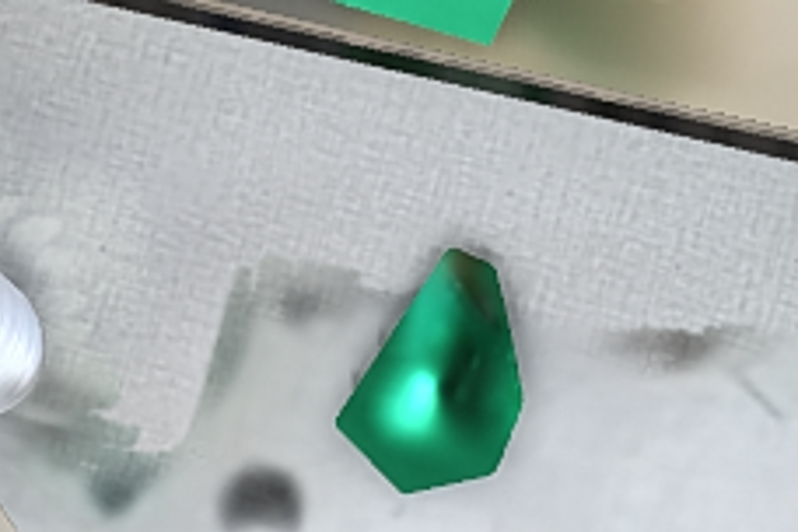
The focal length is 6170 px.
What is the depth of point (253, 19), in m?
1.832
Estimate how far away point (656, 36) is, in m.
1.820
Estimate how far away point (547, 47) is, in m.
1.821
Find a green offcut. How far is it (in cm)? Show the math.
Position in the image: (414, 418)
Edge pixels: (390, 482), (506, 308)
Apparent size = sqrt((506 - 390)^2 + (482 - 308)^2) = 209 px
Physical size: about 6.1 cm
Depth = focal length * physical size / apparent size = 6170 * 6.1 / 209 = 180.1 cm
